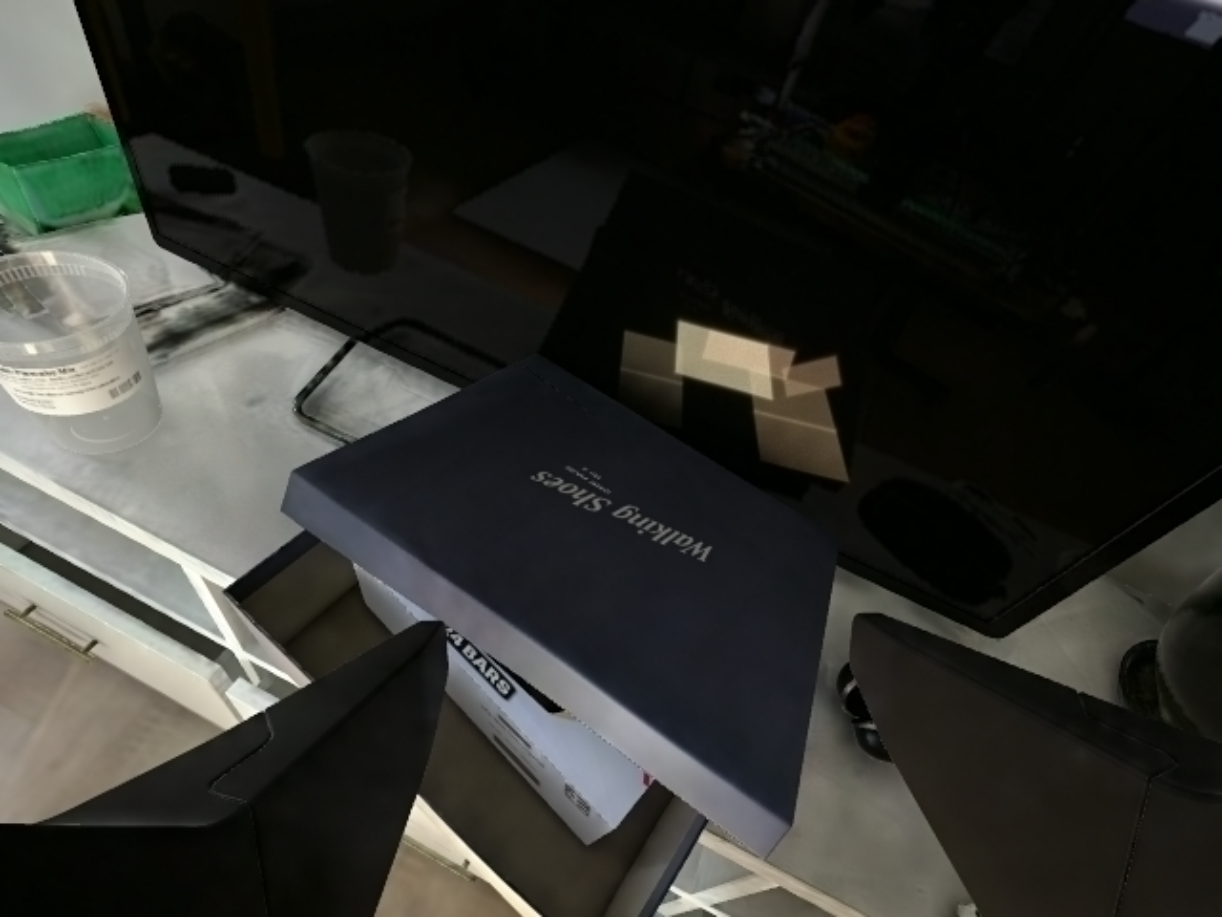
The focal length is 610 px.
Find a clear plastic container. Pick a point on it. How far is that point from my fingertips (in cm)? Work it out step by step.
Where the fingertips would meet: at (651, 645), depth ≈ 10.7 cm
Clear plastic container: at (62, 310), depth ≈ 51.7 cm
Forward = object depth - fingertip depth = 51.7 - 10.7 = 41.0 cm
Right of the fingertips ≈ -47.1 cm
Down from the fingertips ≈ -15.8 cm
Distance = √(forward² + right² + down²) = √(41.0² + (-47.1)² + (-15.8)²) = 64.4 cm
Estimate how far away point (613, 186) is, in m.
0.434
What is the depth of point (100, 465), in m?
0.529
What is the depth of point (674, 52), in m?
0.367
